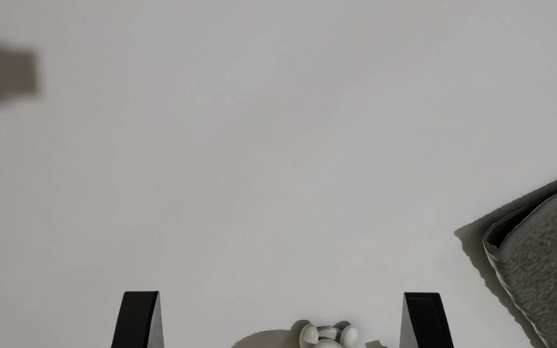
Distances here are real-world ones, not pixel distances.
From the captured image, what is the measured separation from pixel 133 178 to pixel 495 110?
16.6cm

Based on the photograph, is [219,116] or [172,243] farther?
[172,243]

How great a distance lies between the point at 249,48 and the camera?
313mm

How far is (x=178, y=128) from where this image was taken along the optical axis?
33.4cm

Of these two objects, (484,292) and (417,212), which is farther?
(484,292)

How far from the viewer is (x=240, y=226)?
36.9 cm

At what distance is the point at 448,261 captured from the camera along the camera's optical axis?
0.389 meters

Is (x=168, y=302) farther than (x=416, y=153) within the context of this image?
Yes

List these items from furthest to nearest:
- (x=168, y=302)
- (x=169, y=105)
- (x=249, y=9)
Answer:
(x=168, y=302) > (x=169, y=105) > (x=249, y=9)

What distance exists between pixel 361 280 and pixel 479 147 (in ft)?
0.312

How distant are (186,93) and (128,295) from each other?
7.06 inches

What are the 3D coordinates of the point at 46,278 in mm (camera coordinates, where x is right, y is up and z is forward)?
(-117, -53, 383)

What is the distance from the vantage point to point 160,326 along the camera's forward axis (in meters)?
0.159

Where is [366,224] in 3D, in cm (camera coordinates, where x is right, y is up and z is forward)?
(4.3, -2.5, 37.2)

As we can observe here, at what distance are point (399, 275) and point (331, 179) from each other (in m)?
0.074

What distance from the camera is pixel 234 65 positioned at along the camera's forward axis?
31.7 cm

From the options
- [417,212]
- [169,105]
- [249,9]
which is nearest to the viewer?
[249,9]

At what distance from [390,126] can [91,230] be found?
15.1 cm

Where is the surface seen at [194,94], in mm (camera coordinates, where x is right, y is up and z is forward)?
(-36, 34, 324)

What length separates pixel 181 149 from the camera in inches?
13.41

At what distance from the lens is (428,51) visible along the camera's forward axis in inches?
12.50

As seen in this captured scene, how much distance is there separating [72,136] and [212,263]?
9.7cm

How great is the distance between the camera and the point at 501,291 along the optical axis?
404 mm
